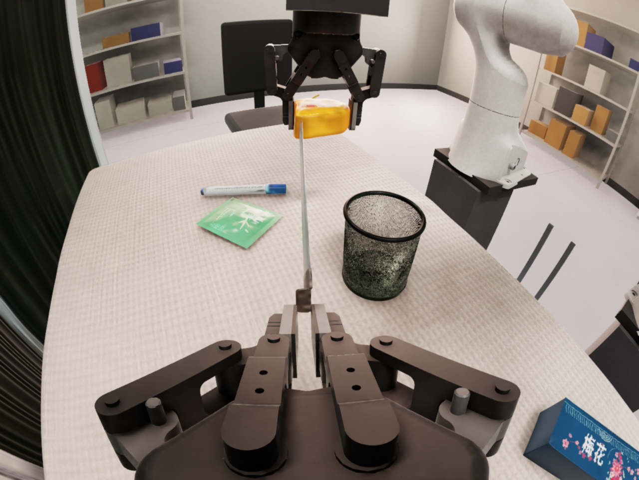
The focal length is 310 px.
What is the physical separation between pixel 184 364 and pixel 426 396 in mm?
82

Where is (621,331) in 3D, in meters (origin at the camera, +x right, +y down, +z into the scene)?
(0.450, 0.137, 0.287)

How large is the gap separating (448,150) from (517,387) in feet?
2.160

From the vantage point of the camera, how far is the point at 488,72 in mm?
444

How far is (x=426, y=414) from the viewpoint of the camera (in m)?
0.089

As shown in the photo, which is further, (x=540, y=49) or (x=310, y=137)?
(x=540, y=49)

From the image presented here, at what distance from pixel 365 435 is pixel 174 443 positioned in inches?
1.78

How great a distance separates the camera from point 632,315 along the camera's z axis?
28.3 cm

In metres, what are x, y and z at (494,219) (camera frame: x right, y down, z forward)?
(0.406, -0.047, 0.635)

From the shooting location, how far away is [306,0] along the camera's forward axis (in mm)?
206

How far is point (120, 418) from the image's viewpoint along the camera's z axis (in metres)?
0.062

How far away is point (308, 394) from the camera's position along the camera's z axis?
81mm

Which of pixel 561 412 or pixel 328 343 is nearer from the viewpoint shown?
pixel 328 343

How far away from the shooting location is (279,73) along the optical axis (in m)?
1.557

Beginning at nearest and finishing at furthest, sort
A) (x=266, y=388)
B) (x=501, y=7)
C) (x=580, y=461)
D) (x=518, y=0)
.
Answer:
(x=266, y=388)
(x=580, y=461)
(x=518, y=0)
(x=501, y=7)

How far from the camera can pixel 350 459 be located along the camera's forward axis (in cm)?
5.4

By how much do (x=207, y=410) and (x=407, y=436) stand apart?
0.071 meters
